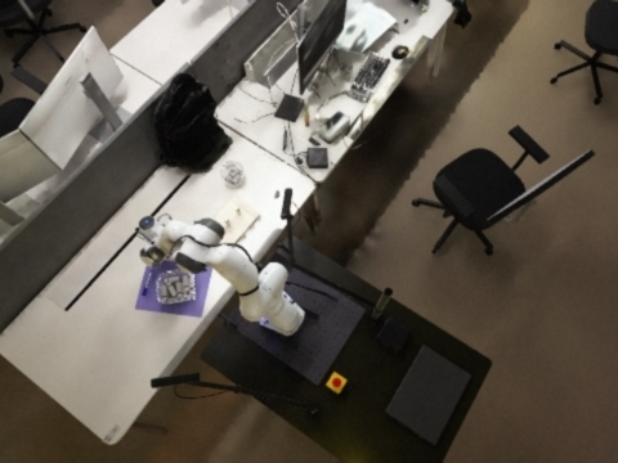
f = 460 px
Q: Report the depth value at the dark grey slab at pixel column 438, row 383.
A: 2.03 m, roughly.
Q: What distance separates the small black box at pixel column 386, row 336 from the camera?
A: 2.08 m.
Q: Given 5.8 m, is the keyboard at pixel column 363, row 94 nearer the camera than that? Yes or no?
A: Yes.
Q: Does the surface at column 486, row 306 fall at a range of less than 5 m from the camera? Yes or no?
A: Yes.
Q: Work out how far the clear plastic box at pixel column 173, row 287 is from the camera's viewpoint.
A: The camera is 2.20 m from the clear plastic box at pixel column 173, row 287.
Q: Depth to the surface at column 440, row 279, please.
A: About 3.00 m.
Q: Can you measure the small black box at pixel column 386, row 336 to the keyboard at pixel column 363, row 94?
A: Just about 1.42 m.
Q: What's the as-the-crow-flies distance from the surface at column 319, row 264 to the dark grey slab at pixel column 438, row 383?
A: Around 0.78 m, point to point.
